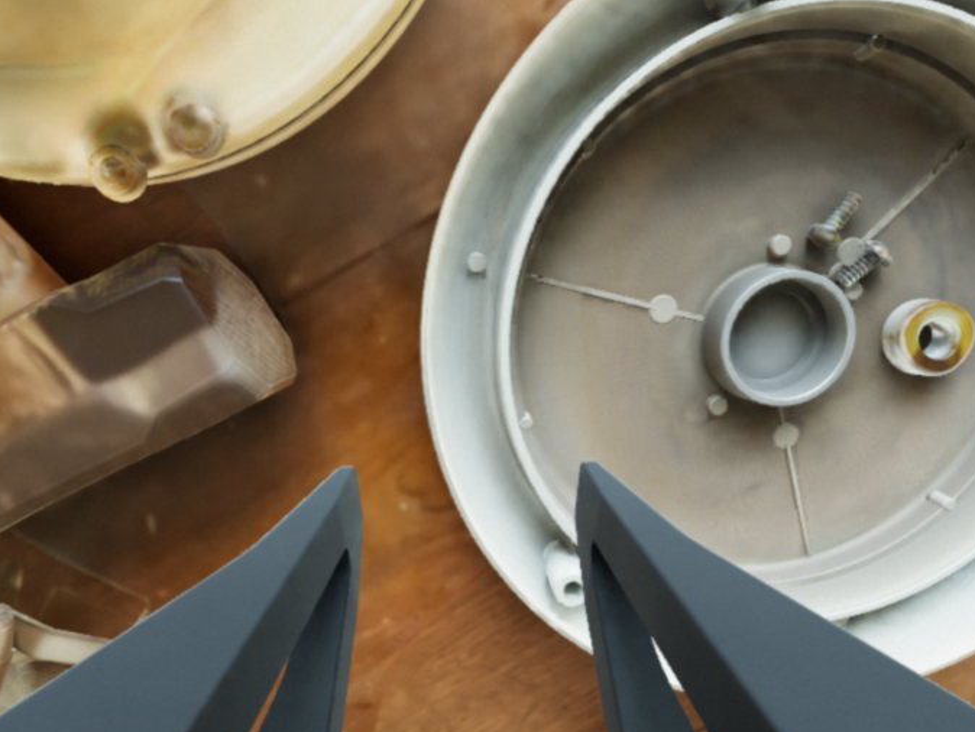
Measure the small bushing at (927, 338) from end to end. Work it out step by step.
Physical size ≈ 2.1 cm
Endpoints: (927, 299), (927, 376)
Size in the image = 376 - 299 = 77 px
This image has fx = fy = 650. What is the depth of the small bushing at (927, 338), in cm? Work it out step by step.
Depth = focal length × physical size / size in the image = 650 × 2.1 / 77 = 17.7 cm
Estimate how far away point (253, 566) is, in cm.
7.6
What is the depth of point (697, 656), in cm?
6.3
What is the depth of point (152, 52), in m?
0.122
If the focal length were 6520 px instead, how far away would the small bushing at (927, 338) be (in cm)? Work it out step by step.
Depth = focal length × physical size / size in the image = 6520 × 2.1 / 77 = 177.8 cm
